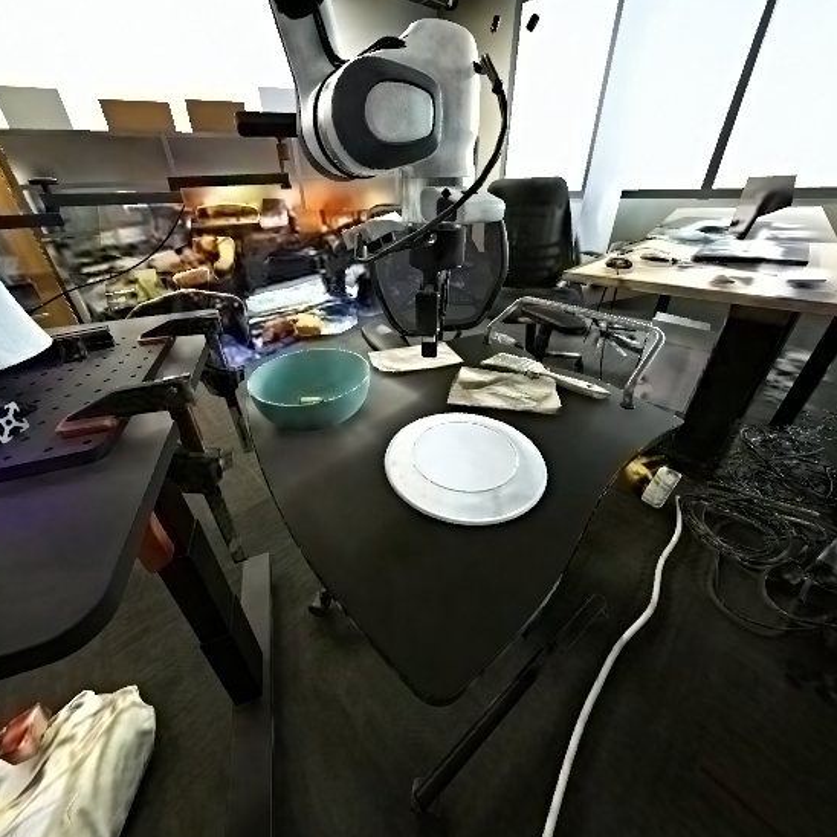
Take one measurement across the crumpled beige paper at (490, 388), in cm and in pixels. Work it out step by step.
True size ≈ 15.9 cm
Edge pixels: (452, 385), (558, 395)
Size in pixels = √((558 − 452)² + (395 − 385)²) = 106 px
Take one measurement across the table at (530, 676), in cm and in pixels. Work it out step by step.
True size ≈ 56.7 cm
Edge pixels: (414, 814), (600, 595)
Size in pixels = √((600 − 414)² + (814 − 595)²) = 287 px
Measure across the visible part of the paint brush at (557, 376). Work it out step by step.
True size ≈ 20.1 cm
Edge pixels: (490, 357), (610, 392)
Size in pixels = √((610 − 490)² + (392 − 357)²) = 125 px
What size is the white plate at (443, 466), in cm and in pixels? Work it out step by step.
True size ≈ 18.7 cm
Edge pixels: (384, 468), (546, 468)
Size in pixels = 546 − 384 = 162 px
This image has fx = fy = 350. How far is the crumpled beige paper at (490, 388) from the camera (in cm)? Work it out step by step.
Distance = focal length × true size / size in pixels = 350 × 15.9 / 106 = 52.5 cm
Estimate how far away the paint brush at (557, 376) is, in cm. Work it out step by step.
Distance = focal length × true size / size in pixels = 350 × 20.1 / 125 = 56.3 cm
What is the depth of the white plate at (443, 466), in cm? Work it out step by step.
Distance = focal length × true size / size in pixels = 350 × 18.7 / 162 = 40.4 cm
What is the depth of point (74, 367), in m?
0.413
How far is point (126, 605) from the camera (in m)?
0.971
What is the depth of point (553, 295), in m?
1.832
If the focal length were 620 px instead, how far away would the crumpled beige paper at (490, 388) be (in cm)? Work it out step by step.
Distance = focal length × true size / size in pixels = 620 × 15.9 / 106 = 93.0 cm
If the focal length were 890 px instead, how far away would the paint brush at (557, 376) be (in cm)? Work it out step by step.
Distance = focal length × true size / size in pixels = 890 × 20.1 / 125 = 143.1 cm
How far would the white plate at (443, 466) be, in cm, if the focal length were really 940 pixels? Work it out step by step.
Distance = focal length × true size / size in pixels = 940 × 18.7 / 162 = 108.5 cm
